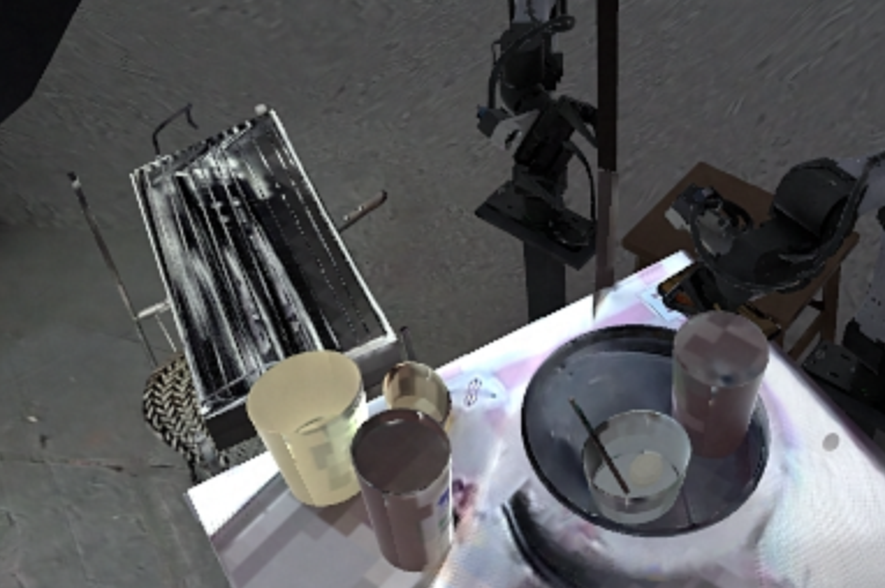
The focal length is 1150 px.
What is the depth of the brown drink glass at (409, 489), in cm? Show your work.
True size ≈ 8.5 cm
Edges: (361, 489), (451, 489)
Size in pixels = 451 - 361 = 90 px
Distance from the camera = focal length · true size / size in pixels = 1150 · 8.5 / 90 = 108.6 cm
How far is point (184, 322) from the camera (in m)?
1.432
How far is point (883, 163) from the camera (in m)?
1.276
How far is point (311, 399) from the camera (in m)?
1.219
